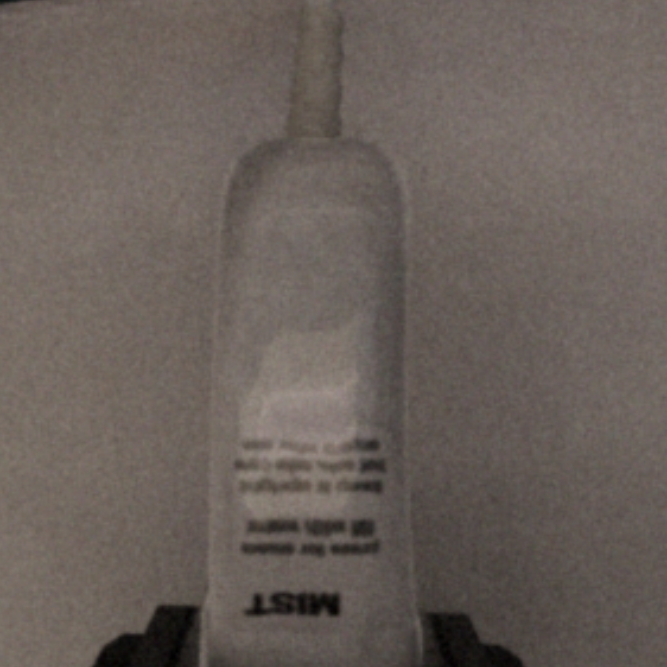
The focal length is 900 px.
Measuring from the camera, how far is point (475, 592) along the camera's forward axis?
239 mm

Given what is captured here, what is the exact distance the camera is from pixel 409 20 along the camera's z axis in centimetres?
25.5

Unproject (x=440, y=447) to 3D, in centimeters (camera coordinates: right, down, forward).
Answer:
(2.8, 3.1, 24.3)

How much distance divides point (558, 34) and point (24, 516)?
198mm

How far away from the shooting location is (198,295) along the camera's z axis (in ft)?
0.806

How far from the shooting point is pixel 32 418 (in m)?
0.241

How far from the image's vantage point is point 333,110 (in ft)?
0.574

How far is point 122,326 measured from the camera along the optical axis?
0.244 metres

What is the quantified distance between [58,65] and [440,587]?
178mm

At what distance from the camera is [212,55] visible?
0.253 metres

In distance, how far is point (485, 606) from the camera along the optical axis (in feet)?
0.783

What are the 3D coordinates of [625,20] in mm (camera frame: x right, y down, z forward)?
(83, -89, 258)

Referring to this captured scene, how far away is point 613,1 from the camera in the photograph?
25.8 cm

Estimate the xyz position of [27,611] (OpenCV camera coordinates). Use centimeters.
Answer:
(-8.1, 7.3, 23.5)
